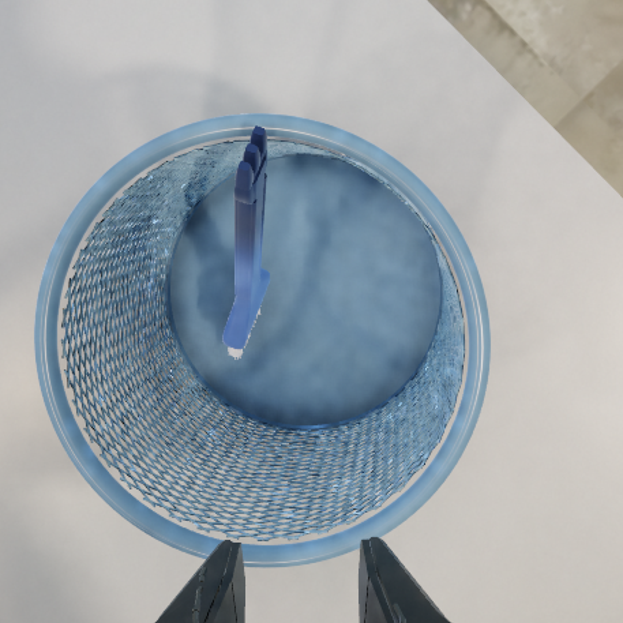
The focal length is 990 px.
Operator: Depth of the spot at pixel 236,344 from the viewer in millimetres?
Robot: The spot at pixel 236,344 sits about 258 mm away.
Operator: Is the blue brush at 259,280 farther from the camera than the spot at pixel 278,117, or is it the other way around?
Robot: The blue brush at 259,280 is the farther one.
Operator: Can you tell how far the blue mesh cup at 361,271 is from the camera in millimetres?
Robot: Approximately 281 mm.
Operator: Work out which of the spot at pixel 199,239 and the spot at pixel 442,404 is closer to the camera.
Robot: It's the spot at pixel 442,404.
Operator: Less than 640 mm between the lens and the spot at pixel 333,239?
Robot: yes
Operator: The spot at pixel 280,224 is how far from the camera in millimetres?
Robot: 281 mm, roughly.
